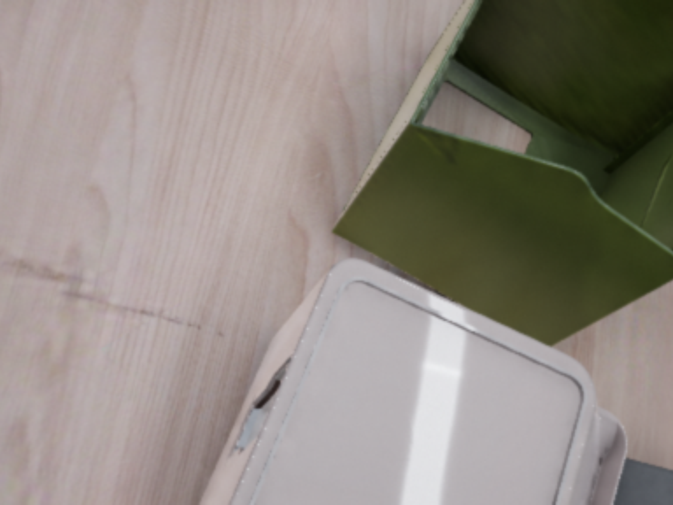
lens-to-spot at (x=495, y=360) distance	37.5 centimeters
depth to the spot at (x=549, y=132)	55.8 centimeters
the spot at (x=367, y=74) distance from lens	54.1 centimeters
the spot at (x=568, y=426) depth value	37.3 centimeters
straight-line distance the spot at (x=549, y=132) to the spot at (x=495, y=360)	22.2 centimeters
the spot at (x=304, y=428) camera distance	34.6 centimeters
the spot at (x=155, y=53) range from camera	51.0 centimeters
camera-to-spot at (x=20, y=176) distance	46.7 centimeters
